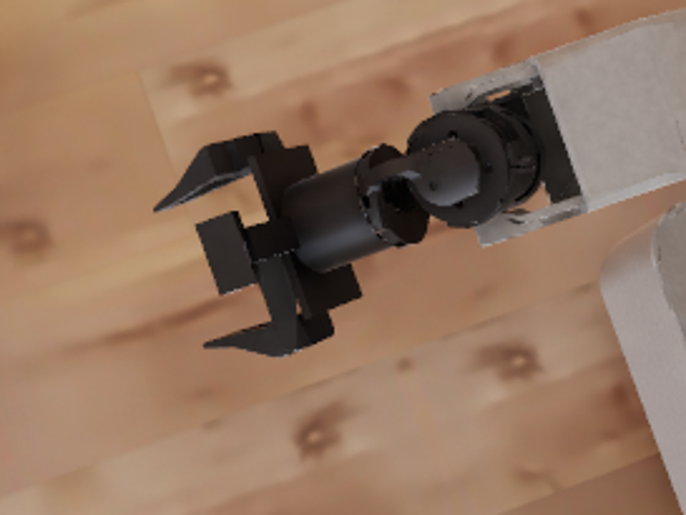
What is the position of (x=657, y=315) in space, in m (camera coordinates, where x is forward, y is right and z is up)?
(1.427, 0.294, -0.054)

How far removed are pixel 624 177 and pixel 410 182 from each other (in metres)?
0.117

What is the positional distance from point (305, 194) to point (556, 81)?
164mm

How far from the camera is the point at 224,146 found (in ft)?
3.027

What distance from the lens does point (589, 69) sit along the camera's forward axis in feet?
2.733

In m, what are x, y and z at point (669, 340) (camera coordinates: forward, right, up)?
(1.415, 0.303, -0.076)

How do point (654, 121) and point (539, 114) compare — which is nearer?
point (654, 121)

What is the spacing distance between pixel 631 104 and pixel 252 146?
239mm

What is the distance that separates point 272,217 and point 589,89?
20.0 centimetres

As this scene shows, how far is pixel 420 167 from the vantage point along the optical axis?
83.7cm

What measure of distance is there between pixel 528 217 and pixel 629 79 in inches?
3.69

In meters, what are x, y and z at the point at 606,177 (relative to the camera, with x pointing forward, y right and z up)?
(0.834, 0.145, 0.044)

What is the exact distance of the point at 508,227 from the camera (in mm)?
847

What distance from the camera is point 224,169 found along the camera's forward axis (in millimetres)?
915

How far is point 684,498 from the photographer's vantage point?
1.524 metres

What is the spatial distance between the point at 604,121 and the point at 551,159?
0.238 feet

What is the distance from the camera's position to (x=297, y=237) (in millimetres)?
894

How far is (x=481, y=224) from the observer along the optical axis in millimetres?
852

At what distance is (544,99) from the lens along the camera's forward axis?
90.4 centimetres
